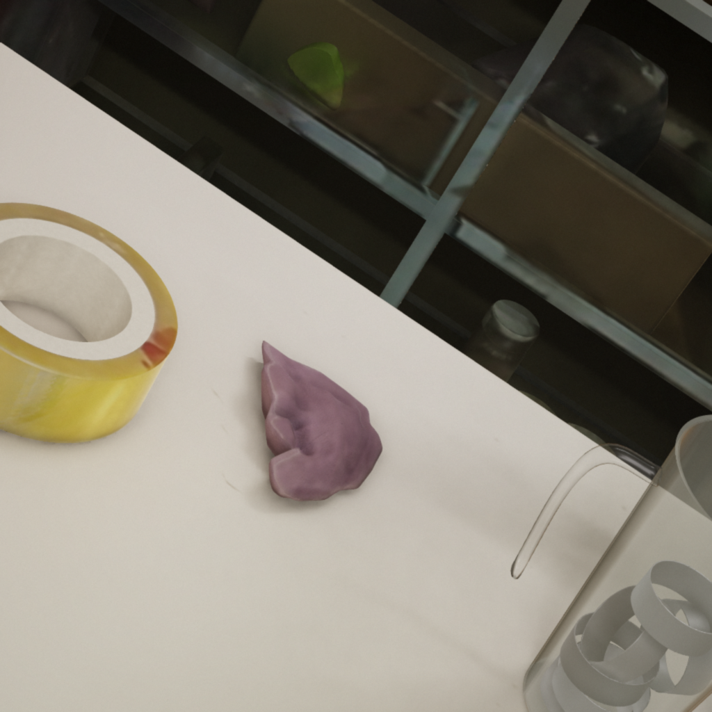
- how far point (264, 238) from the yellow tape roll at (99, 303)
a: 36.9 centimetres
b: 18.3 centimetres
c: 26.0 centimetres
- b
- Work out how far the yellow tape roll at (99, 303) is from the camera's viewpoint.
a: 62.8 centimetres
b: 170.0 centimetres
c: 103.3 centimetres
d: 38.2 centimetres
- c
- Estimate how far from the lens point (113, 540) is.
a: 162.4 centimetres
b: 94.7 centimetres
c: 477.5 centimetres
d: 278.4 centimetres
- b
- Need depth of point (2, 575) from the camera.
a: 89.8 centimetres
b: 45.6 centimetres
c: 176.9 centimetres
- a
